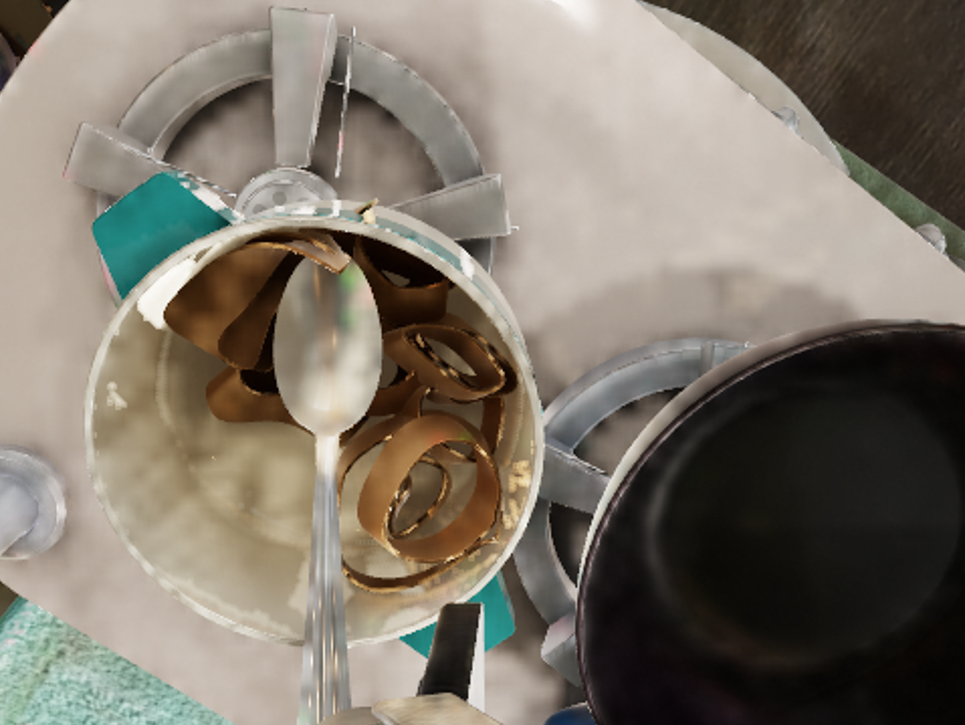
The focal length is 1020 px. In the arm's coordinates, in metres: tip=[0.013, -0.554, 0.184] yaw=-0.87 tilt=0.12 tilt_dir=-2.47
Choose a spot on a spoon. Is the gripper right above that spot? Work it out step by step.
Spoon: at (328, 324)
Going straight down, the gripper lands at: (646, 311)
Gap right in the image ≈ -0.097 m
Gap up in the image ≈ 0.012 m
Image right, in the arm's axes = (cos(yaw), sin(yaw)) = (cos(-0.87), sin(-0.87)) = (0.645, -0.764)
Image up, in the arm's axes = (-sin(yaw), cos(yaw)) = (0.764, 0.645)
Move = gap right × image right + gap up × image up = -0.097 × (0.645, -0.764) + 0.012 × (0.764, 0.645) = (-0.053, 0.082) m
Goal = tip + move = (0.013, -0.554) + (-0.053, 0.082) = (-0.040, -0.472) m
Distance to move = √((-0.053)² + 0.082²) = 0.098 m
Lined up (within 0.02 m)? 0.098 ≥ 0.02, so no
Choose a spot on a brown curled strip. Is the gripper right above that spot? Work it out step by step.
Brown curled strip: at (392, 586)
Going straight down, the gripper lands at: (646, 311)
Gap right in the image ≈ -0.079 m
Gap up in the image ≈ -0.066 m
Image right, in the arm's axes = (cos(yaw), sin(yaw)) = (cos(-0.87), sin(-0.87)) = (0.645, -0.764)
Image up, in the arm's axes = (-sin(yaw), cos(yaw)) = (0.764, 0.645)
Move = gap right × image right + gap up × image up = -0.079 × (0.645, -0.764) + (-0.066) × (0.764, 0.645) = (-0.101, 0.018) m
Goal = tip + move = (0.013, -0.554) + (-0.101, 0.018) = (-0.088, -0.536) m
Distance to move = √((-0.101)² + 0.018²) = 0.103 m
Lined up (within 0.02 m)? 0.103 ≥ 0.02, so no
